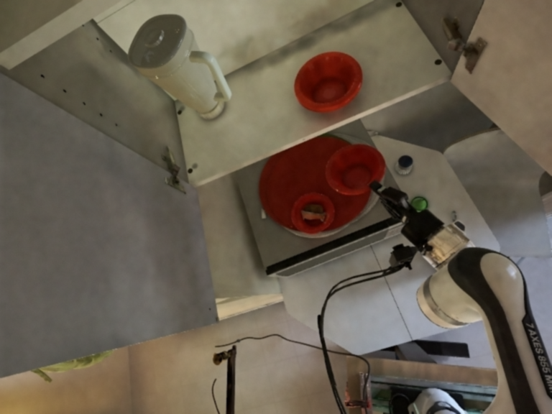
**Question:** Can you tell how far the red place mat at column 271, row 161 is from the camera? Use inches.
**Answer:** 42.8 inches

**Question:** Work out how much farther the red bowl at column 306, row 229 lies from the camera than the blender jar at column 187, row 82 does. Use inches.
**Answer:** 12.8 inches

**Question:** distance the red bowl at column 306, row 229 and the spot at pixel column 491, row 152
Use inches.
**Answer:** 37.9 inches

